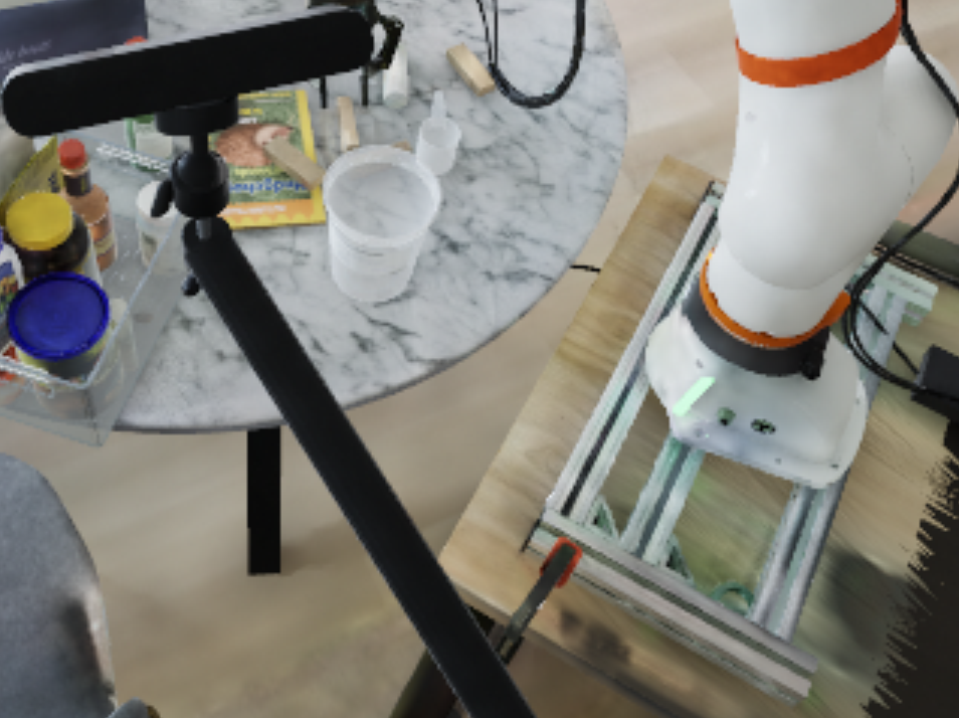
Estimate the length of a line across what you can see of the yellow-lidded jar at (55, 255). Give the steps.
Physical size ≈ 6.3 cm
Edges: (21, 263), (92, 247)
Apparent size = √((92 - 21)² + (263 - 247)²) = 73 px
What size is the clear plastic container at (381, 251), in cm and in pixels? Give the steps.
Physical size ≈ 16.1 cm
Edges: (341, 289), (401, 149)
Apparent size = √((401 - 341)² + (289 - 149)²) = 152 px
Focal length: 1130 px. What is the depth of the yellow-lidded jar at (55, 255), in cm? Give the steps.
Distance = focal length · physical size / apparent size = 1130 · 6.3 / 73 = 97.5 cm
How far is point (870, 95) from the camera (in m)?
0.794
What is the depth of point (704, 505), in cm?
111.4
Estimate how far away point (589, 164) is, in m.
1.328
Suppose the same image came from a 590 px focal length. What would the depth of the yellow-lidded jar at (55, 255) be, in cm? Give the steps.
Distance = focal length · physical size / apparent size = 590 · 6.3 / 73 = 50.9 cm
